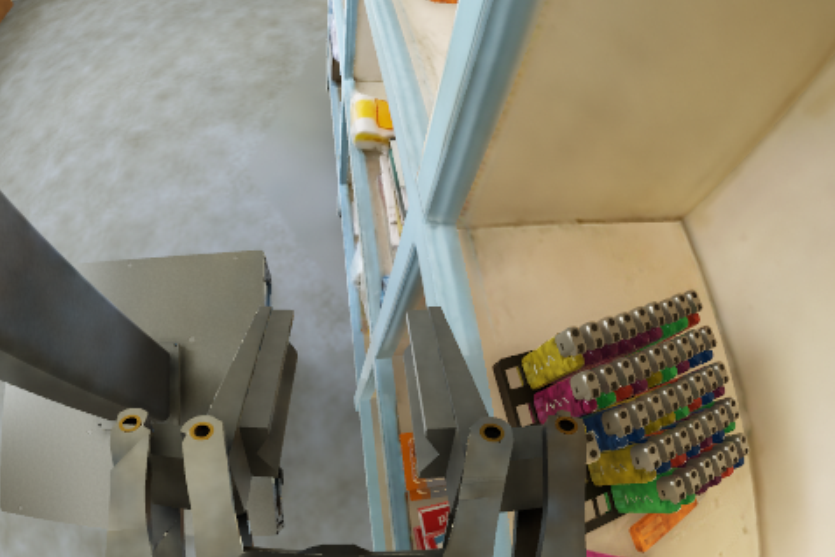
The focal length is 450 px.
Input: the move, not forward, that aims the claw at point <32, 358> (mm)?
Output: 327 mm left, 155 mm down
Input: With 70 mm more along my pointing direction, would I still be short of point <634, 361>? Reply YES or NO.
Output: NO
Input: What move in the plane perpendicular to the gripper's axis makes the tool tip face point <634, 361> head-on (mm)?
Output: 162 mm right, 55 mm down
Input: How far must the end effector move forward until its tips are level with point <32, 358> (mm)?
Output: Around 153 mm
